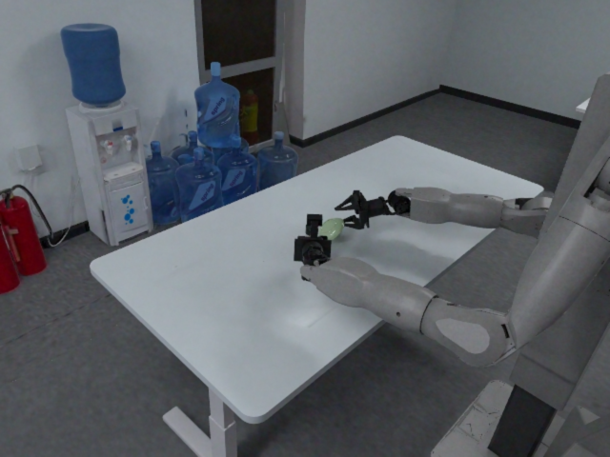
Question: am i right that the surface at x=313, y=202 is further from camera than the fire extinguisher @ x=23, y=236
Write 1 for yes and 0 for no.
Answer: 0

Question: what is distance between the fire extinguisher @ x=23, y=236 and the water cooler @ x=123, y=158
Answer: The fire extinguisher @ x=23, y=236 and the water cooler @ x=123, y=158 sit about 0.66 m from each other.

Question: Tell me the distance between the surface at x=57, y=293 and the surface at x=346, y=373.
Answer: The surface at x=57, y=293 and the surface at x=346, y=373 are 1.54 m apart.

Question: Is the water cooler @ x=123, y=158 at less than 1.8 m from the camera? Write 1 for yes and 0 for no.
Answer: 0

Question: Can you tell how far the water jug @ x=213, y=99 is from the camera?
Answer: The depth of the water jug @ x=213, y=99 is 2.92 m.

